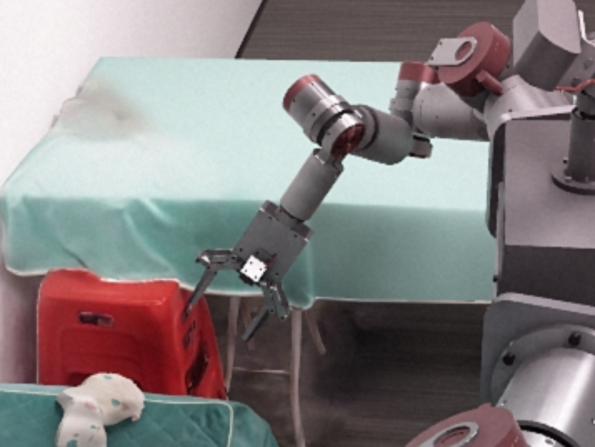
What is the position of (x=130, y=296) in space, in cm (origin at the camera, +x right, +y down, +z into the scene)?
(-31.1, 13.5, 239.8)

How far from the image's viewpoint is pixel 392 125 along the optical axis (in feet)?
6.087

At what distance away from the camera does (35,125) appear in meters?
2.746

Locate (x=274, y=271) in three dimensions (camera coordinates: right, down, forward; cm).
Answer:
(-3.3, 6.7, 182.0)

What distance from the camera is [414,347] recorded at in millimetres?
3240

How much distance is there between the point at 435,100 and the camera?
186.0 centimetres

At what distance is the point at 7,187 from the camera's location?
2.478 meters

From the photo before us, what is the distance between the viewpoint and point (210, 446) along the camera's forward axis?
189.7 centimetres

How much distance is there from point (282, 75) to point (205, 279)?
116.1 centimetres

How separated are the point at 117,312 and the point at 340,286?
42.6 cm

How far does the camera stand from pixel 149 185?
8.176 feet

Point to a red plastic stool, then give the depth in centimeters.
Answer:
(134, 334), 240.4 centimeters

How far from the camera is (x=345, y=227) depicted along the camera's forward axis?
7.897ft

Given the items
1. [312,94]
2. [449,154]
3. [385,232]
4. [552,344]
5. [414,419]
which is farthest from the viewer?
[414,419]

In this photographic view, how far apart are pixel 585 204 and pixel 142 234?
133.4 centimetres

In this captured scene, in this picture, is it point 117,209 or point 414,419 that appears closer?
point 117,209

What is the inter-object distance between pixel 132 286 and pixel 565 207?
1.344 metres
